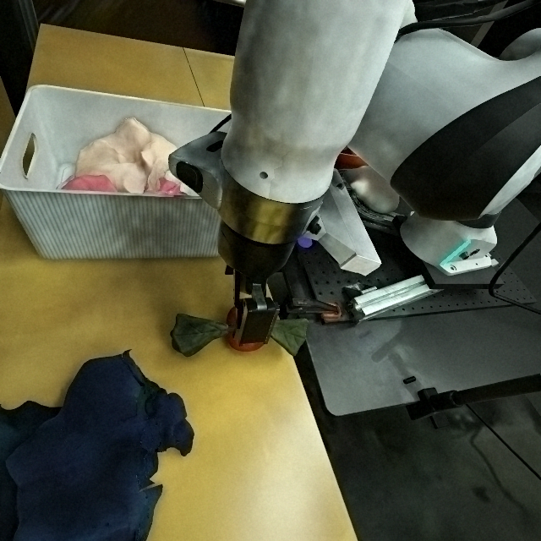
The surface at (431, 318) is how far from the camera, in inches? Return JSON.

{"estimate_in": 27.0}

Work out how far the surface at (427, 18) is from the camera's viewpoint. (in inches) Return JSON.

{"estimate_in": 8.0}

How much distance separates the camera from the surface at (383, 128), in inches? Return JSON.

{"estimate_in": 8.4}

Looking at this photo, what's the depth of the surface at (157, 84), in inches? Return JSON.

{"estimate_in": 39.8}

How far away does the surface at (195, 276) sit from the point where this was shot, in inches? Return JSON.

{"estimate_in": 23.9}

